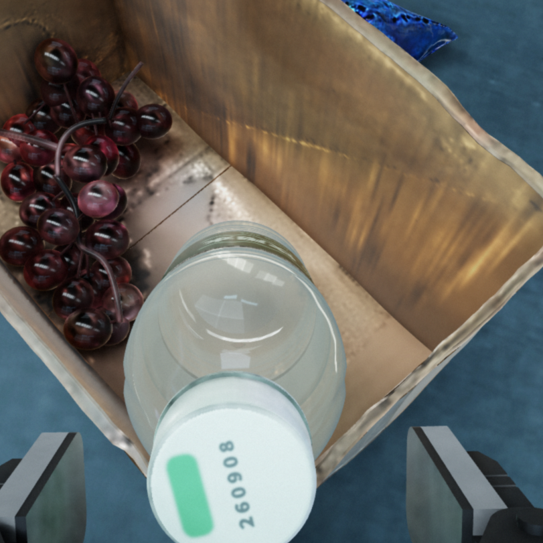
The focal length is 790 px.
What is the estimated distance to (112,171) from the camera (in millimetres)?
367

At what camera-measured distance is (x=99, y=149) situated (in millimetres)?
358

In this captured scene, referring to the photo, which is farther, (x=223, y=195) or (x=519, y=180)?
(x=223, y=195)

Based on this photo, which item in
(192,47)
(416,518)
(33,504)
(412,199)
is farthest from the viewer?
(192,47)

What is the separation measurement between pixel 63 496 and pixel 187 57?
251mm

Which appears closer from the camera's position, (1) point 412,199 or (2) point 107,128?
(1) point 412,199

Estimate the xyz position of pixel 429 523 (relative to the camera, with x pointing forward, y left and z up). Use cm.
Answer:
(13.4, -2.7, -4.3)

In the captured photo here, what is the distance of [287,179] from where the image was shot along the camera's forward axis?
1.192ft

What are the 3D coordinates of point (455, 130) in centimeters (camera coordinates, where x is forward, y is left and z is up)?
(23.7, -5.5, 4.2)

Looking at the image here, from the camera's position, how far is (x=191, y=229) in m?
0.388

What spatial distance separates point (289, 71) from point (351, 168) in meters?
0.045

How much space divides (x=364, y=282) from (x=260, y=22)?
14.2cm

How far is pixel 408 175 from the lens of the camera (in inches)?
10.82

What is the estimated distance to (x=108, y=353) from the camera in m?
0.364

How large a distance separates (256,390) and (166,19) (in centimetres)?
22.6

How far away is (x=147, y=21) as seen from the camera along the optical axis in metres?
0.357

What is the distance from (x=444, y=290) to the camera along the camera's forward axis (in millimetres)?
313
